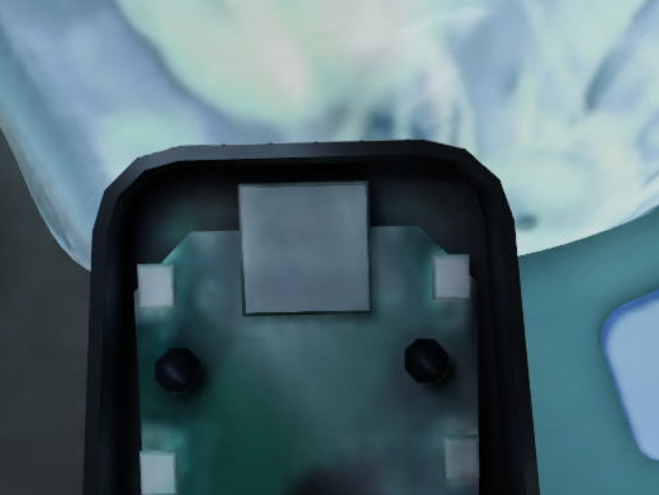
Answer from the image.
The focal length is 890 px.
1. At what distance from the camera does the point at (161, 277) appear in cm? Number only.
7.5
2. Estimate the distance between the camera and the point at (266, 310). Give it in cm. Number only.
7.4
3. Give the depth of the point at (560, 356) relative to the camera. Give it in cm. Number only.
21.9
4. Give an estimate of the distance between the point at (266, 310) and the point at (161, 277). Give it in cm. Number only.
0.9
